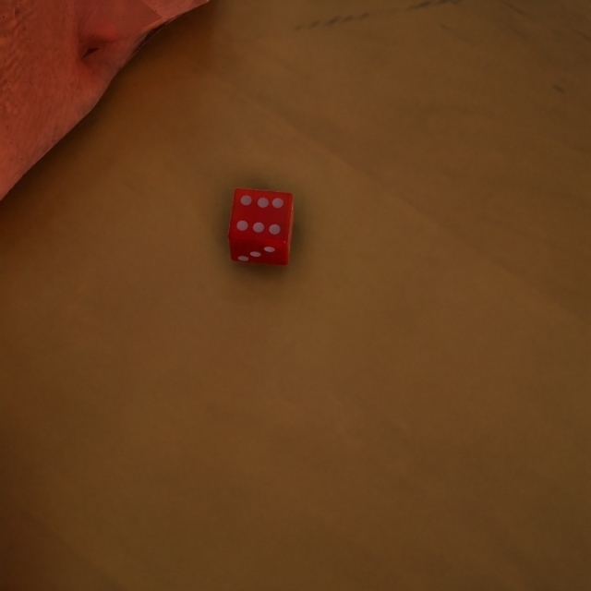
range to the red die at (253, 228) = 31.5 cm
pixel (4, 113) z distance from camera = 30.8 cm
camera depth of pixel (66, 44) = 31.6 cm
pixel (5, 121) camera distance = 31.0 cm
